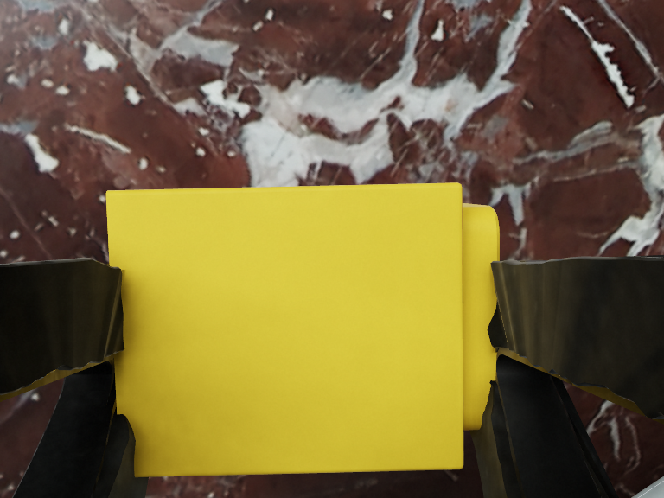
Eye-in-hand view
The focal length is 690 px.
Q: Taking 5 inches as the threshold, is the surface at (x=379, y=415) beyond it from the camera? Yes or no?
A: No.
Q: Distance of the yellow toy brick @ (x=287, y=380) from the lens (inches)?
A: 3.0 inches.
Q: Depth of the surface at (x=402, y=475) from the viewer (inches)?
A: 7.6 inches.
Q: Judging by depth only, is the surface at (x=466, y=366) nearer to the viewer than the surface at (x=294, y=78)? Yes or no?
A: Yes.
Q: Please report the distance between the lens and the surface at (x=402, y=22). Give it in inches.
A: 6.9 inches.
Q: depth from camera for the surface at (x=477, y=140)
Give it in inches.
A: 7.1 inches.
